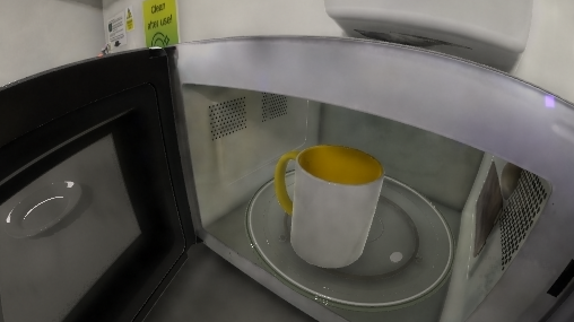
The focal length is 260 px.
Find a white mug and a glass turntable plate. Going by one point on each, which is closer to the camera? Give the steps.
White mug: pixel (345, 182), depth ≈ 27.4 cm
Glass turntable plate: pixel (396, 260), depth ≈ 24.8 cm
Comparison: 24.8 < 27.4
Answer: glass turntable plate
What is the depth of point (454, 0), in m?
0.142
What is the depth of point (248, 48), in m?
0.156
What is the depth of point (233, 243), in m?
0.296
